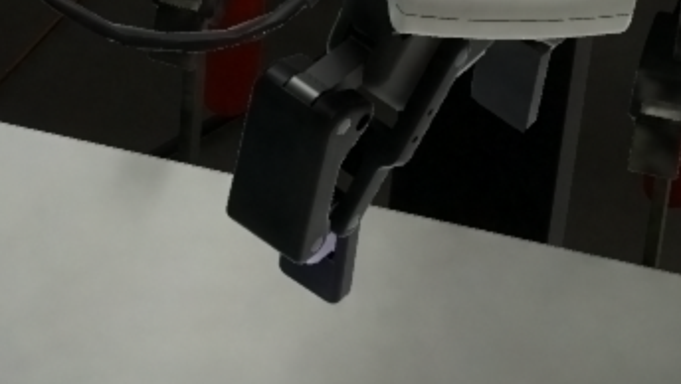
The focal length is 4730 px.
* **closer one (the spot at (282, 115), the spot at (105, 135)):** spot at (282, 115)
* **camera-to-spot at (40, 105) distance (feet):** 8.9
* **depth reading for the spot at (579, 84) (feet):** 6.5
